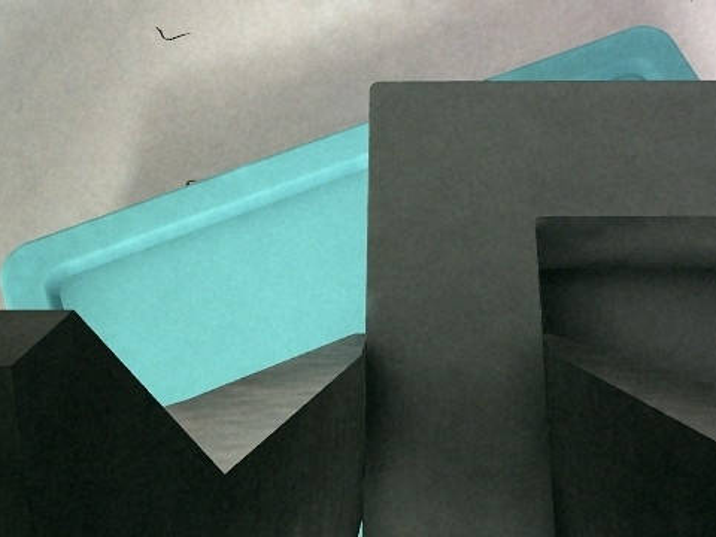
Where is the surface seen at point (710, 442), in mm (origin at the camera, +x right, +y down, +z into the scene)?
(24, 12, 61)

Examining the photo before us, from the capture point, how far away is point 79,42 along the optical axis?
0.456 m

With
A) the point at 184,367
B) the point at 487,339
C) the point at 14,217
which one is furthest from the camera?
the point at 14,217

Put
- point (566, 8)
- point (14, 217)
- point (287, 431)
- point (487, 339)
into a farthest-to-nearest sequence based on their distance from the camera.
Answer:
point (566, 8)
point (14, 217)
point (487, 339)
point (287, 431)

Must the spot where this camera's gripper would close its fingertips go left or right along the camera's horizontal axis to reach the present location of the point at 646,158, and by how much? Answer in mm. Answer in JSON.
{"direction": "right", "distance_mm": 24}

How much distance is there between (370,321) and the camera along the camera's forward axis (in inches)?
4.18

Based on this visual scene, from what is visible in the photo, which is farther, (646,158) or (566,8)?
(566,8)

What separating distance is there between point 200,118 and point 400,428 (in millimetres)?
355

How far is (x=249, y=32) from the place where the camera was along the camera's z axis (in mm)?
455

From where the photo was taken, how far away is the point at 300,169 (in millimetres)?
299

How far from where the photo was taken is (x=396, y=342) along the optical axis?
10.5 centimetres

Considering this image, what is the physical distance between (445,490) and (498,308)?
0.022m

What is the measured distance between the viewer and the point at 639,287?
0.123 m

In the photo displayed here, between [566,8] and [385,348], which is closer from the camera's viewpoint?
[385,348]

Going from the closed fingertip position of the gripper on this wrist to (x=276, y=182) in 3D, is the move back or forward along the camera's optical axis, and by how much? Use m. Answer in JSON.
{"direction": "forward", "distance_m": 0.185}

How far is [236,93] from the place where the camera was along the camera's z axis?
0.440m

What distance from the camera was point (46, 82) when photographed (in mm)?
448

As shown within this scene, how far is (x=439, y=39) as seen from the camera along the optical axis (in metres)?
0.448

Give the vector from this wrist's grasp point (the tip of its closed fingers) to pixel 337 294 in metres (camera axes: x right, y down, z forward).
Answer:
(-0.017, -0.006, 0.173)

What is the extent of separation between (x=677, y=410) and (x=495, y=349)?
0.117 feet

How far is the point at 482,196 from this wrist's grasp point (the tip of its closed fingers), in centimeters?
2.3

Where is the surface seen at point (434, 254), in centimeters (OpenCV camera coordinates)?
(0.9, -0.2, 10.9)

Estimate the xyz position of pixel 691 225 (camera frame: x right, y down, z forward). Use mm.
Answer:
(41, -5, 112)

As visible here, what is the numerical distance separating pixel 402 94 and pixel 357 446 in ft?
0.155

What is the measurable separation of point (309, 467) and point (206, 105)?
38.1cm

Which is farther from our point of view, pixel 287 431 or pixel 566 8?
pixel 566 8
